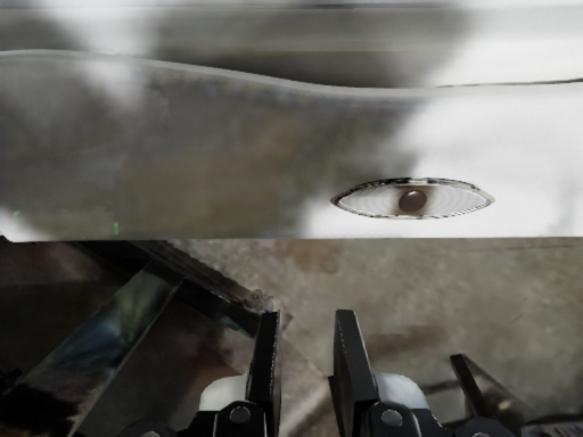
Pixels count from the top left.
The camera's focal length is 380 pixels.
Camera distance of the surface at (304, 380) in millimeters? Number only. 1250
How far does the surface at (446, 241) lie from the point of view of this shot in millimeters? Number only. 1134
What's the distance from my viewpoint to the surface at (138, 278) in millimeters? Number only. 901
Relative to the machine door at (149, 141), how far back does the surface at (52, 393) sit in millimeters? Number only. 328
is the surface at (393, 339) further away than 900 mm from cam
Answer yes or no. yes
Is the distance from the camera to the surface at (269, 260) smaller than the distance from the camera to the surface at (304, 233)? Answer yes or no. no
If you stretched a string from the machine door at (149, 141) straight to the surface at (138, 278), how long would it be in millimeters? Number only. 767
